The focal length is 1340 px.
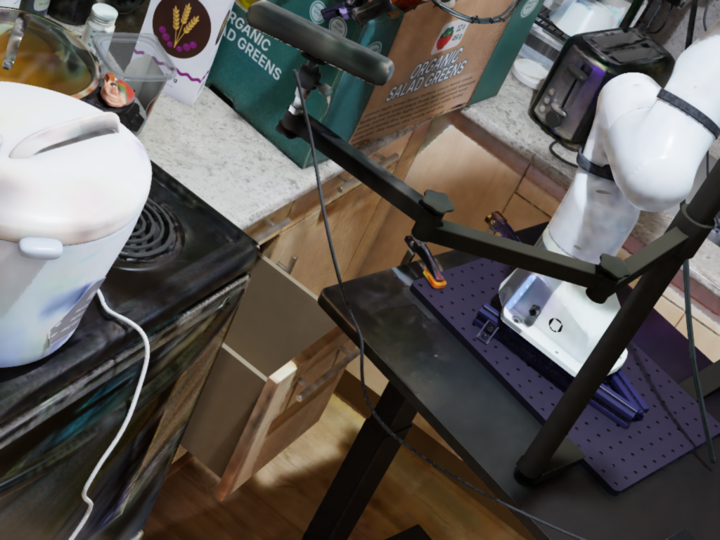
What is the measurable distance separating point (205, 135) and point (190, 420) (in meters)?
0.471

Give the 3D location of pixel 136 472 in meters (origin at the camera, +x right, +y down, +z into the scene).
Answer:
(-0.349, 0.316, 2.089)

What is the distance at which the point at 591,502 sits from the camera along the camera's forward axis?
1.874 m

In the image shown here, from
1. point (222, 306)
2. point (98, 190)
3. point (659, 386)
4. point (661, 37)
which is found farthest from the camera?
point (661, 37)

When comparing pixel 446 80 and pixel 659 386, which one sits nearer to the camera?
pixel 659 386

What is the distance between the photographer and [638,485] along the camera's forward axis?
193.8 centimetres

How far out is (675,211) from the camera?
297.2 cm

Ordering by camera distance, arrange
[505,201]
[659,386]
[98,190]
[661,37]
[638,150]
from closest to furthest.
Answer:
[98,190], [638,150], [659,386], [505,201], [661,37]

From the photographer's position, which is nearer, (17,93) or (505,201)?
(17,93)

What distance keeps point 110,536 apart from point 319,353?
1.511 ft

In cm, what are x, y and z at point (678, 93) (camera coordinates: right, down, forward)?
(42.9, -23.8, 180.2)

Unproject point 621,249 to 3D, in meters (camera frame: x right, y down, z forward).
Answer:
(0.499, -0.040, 2.553)

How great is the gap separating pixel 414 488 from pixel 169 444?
3.273 feet

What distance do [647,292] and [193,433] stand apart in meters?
0.902

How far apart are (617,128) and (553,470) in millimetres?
484

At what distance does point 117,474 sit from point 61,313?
54.6 cm

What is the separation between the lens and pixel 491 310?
2.060 metres

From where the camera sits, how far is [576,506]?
1.856 m

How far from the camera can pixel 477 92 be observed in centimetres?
258.0

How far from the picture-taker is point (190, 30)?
7.062ft

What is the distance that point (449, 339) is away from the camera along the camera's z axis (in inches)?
80.11

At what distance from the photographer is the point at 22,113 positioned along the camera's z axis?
1521 millimetres

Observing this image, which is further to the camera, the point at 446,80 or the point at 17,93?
the point at 446,80
